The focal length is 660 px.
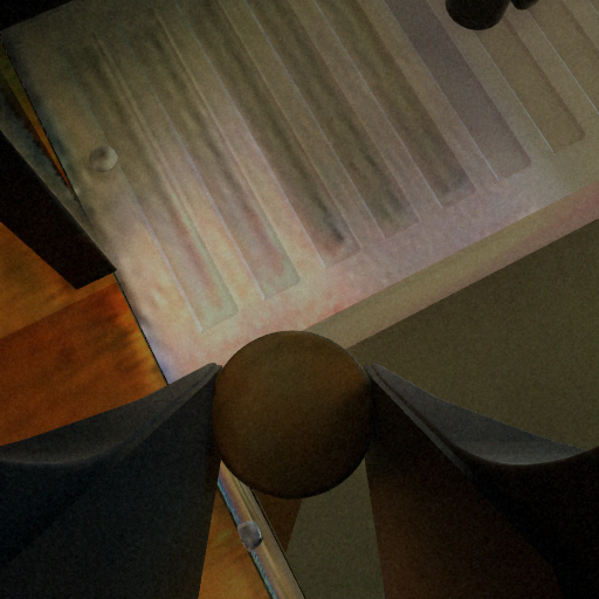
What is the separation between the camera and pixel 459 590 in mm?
62

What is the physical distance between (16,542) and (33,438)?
0.027 meters

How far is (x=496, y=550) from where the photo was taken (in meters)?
0.051

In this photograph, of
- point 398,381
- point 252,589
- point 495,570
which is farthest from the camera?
point 252,589

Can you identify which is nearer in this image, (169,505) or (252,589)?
(169,505)

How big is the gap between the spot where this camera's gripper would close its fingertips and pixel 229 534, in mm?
51

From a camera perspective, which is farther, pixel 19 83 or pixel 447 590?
pixel 19 83

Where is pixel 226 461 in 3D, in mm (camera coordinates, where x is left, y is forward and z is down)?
(12, 111, 27)

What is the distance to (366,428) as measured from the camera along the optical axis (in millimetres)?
112

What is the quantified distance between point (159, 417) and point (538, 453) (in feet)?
0.145

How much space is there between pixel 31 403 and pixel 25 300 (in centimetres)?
2.7

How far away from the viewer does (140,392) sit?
167mm

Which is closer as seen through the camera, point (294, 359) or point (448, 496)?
point (448, 496)

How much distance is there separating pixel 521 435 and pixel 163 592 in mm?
48

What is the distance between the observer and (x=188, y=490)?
0.316 ft

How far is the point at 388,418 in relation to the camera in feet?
0.318

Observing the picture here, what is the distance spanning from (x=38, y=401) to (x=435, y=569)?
0.405 ft

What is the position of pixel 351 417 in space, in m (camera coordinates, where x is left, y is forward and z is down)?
(-0.009, 0.112, 0.020)

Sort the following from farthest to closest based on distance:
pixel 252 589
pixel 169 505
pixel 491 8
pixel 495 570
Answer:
1. pixel 491 8
2. pixel 252 589
3. pixel 169 505
4. pixel 495 570

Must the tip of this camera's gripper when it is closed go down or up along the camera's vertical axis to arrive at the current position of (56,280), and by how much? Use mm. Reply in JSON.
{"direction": "up", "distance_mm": 21}

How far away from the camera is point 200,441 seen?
0.341ft

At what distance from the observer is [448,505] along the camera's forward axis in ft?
0.213

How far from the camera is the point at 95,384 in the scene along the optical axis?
0.167 m

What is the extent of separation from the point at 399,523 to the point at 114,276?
10.9 cm

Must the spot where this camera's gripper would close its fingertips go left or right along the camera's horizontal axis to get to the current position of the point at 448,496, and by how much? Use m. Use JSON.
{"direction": "right", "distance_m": 0.017}

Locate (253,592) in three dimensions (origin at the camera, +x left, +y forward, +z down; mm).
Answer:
(11, 156, 69)

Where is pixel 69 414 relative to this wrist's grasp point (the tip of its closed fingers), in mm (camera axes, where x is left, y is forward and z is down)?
(55, 33, 13)
